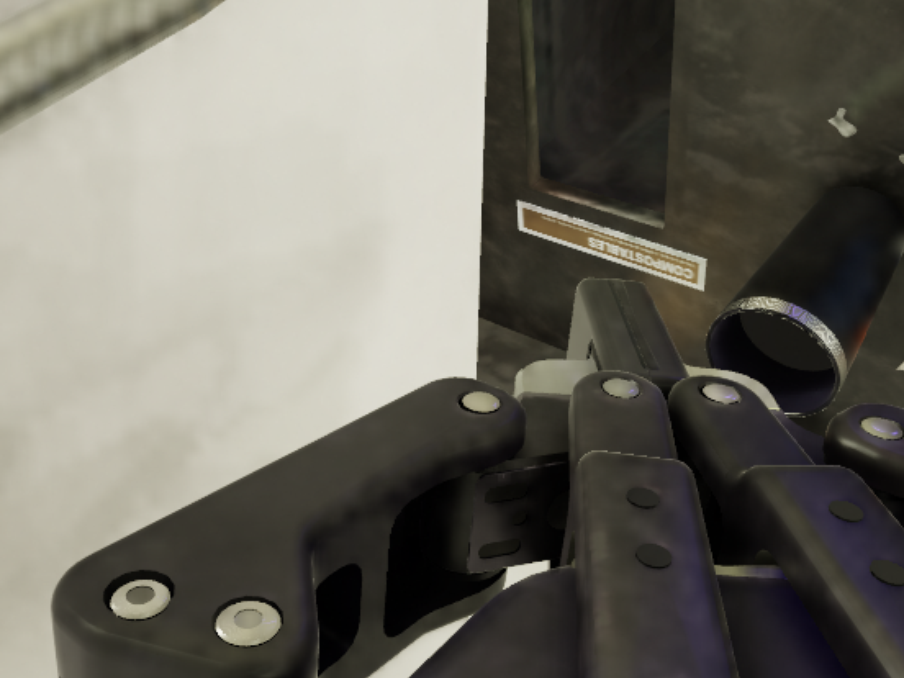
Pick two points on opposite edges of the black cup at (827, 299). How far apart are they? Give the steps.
Actual span ≈ 7.6 cm
Endpoints: (765, 260), (869, 327)
Apparent span = √((869 − 765)² + (327 − 260)²) = 124 px
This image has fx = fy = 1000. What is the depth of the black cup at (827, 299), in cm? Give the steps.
Depth = focal length × actual span ÷ apparent span = 1000 × 7.6 ÷ 124 = 61.3 cm
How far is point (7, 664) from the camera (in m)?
0.167
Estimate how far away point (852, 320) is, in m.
0.618
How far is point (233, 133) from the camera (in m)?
0.159
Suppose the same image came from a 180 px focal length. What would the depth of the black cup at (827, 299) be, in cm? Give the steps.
Depth = focal length × actual span ÷ apparent span = 180 × 7.6 ÷ 124 = 11.0 cm
